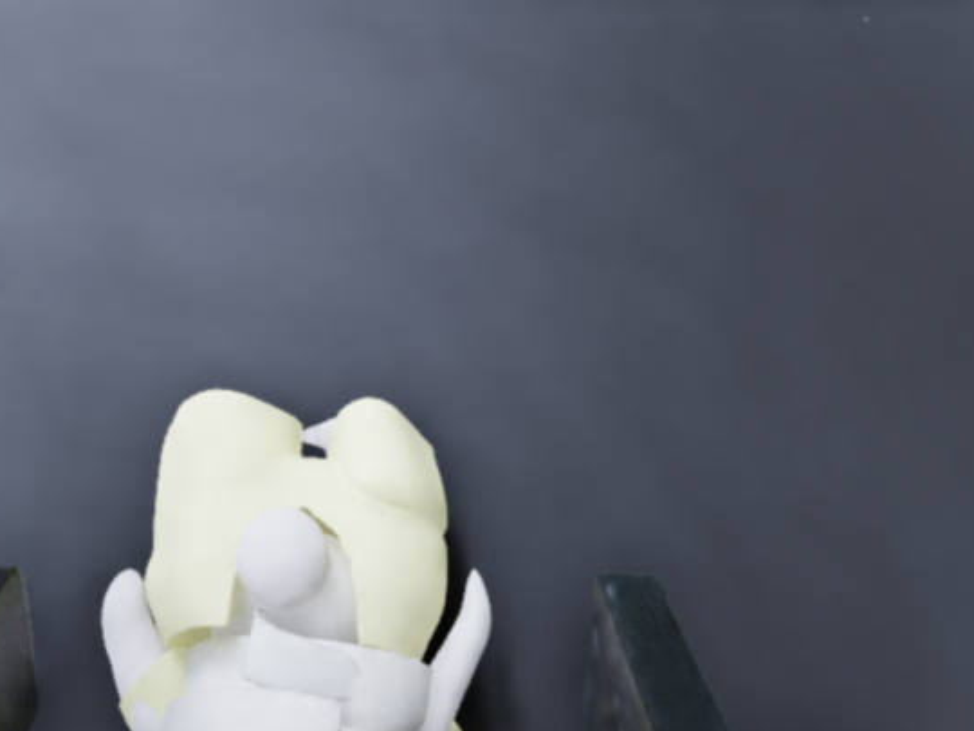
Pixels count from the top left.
The jaws are nearer to one of the point at 588,408 and the point at 772,244, namely the point at 588,408.
